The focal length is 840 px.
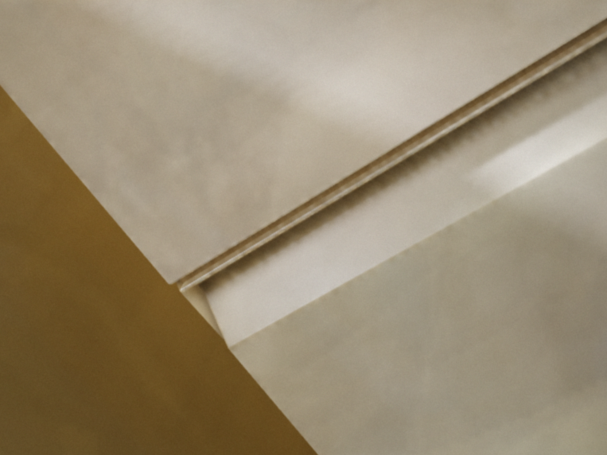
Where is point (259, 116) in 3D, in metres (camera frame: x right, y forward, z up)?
(-0.014, 0.259, 0.034)

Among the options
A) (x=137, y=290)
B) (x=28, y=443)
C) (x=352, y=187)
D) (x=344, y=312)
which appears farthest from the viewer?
(x=137, y=290)

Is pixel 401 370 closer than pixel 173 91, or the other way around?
pixel 173 91

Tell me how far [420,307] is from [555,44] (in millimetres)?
97

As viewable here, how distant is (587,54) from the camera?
0.828ft

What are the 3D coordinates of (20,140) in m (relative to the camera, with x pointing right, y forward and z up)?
(-0.145, 0.429, 0.045)

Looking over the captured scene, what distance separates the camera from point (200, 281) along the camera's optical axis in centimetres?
29.1

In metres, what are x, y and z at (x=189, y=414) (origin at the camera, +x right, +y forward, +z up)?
(-0.060, 0.439, -0.098)

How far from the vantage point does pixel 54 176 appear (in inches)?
17.24

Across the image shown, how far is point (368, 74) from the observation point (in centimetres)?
24.9

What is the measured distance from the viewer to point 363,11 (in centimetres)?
24.1

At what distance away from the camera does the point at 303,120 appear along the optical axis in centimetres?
25.8

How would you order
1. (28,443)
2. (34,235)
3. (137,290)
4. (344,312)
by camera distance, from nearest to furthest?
(344,312) → (28,443) → (34,235) → (137,290)

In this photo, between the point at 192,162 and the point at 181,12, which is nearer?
the point at 181,12

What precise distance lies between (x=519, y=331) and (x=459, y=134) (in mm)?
70

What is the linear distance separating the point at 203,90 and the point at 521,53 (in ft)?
0.31

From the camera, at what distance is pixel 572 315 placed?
0.911 feet

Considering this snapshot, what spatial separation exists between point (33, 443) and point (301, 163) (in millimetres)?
175

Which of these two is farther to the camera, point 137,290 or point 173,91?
point 137,290

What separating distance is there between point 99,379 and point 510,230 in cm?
21.8

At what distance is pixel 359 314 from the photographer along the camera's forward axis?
0.945 ft

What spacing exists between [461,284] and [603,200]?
0.170 feet

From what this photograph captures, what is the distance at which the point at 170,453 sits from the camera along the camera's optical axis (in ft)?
1.35
